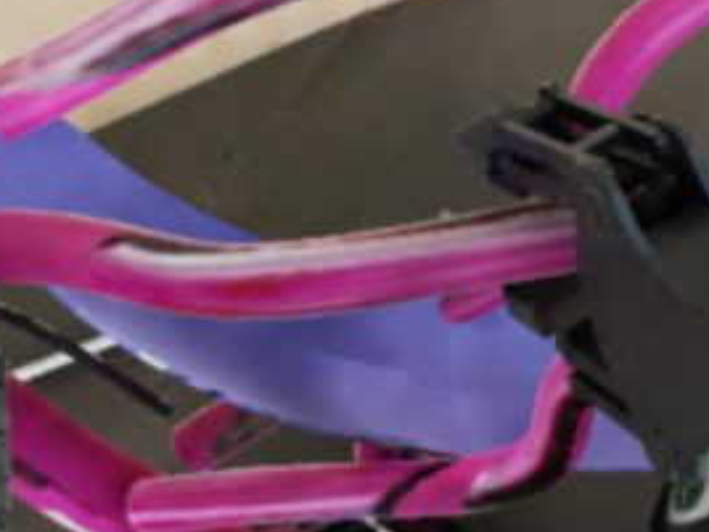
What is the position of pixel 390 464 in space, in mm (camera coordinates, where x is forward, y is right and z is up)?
(950, 10, -56)

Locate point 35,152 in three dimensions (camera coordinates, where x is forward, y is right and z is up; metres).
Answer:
(0.885, -0.084, 0.030)

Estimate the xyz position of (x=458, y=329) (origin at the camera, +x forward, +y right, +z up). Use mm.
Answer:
(983, 31, -19)

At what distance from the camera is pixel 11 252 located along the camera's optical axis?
83.9cm

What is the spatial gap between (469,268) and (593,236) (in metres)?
0.05

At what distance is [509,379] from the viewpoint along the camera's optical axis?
98.5 cm

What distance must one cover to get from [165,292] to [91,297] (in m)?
0.08

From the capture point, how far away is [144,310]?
915 mm

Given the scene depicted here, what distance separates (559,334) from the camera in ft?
2.65

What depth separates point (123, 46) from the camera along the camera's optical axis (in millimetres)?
866

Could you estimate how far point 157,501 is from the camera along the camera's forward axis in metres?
0.98

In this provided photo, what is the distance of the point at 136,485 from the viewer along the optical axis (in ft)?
3.25

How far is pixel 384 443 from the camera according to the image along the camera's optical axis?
939 mm

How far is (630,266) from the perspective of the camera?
741mm
